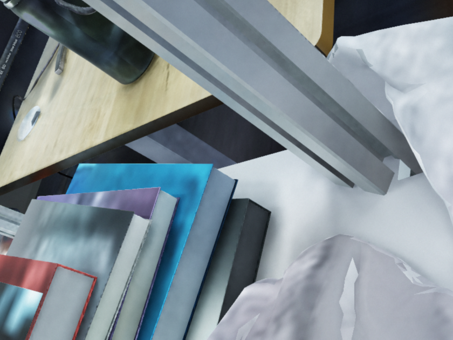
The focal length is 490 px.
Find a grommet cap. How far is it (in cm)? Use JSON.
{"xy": [26, 125], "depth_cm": 93.8}
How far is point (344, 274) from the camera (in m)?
0.352
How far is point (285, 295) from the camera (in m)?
0.361
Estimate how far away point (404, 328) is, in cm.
28.9
